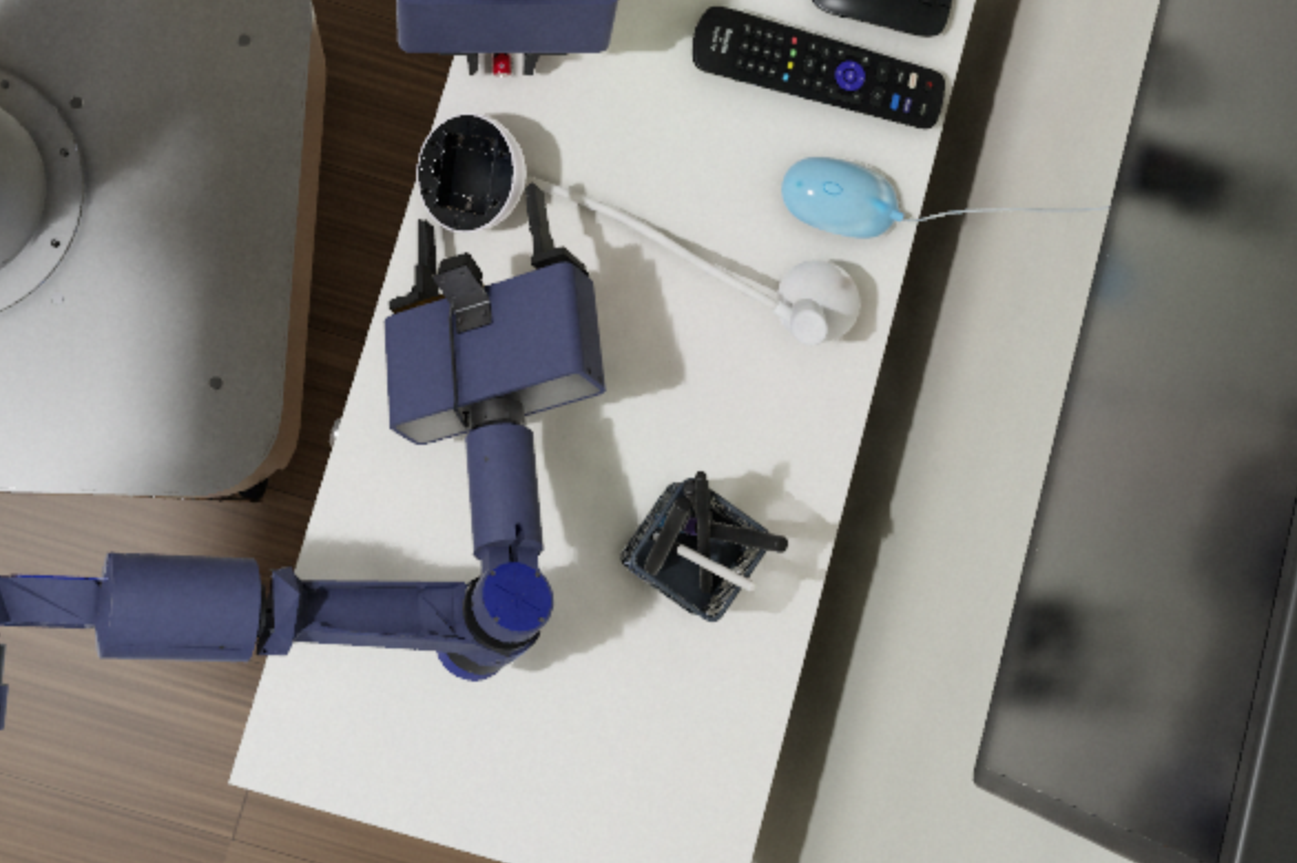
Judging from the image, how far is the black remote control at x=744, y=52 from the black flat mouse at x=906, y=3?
Going straight from the black remote control at x=744, y=52 to the black flat mouse at x=906, y=3 covers 0.13 metres.

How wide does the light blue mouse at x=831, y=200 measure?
The span of the light blue mouse at x=831, y=200 from edge to edge is 0.06 metres.

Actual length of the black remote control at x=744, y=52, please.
The physical length of the black remote control at x=744, y=52 comes to roughly 0.20 metres.

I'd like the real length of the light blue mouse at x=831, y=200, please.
The actual length of the light blue mouse at x=831, y=200 is close to 0.09 metres.

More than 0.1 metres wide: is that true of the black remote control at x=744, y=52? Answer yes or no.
no

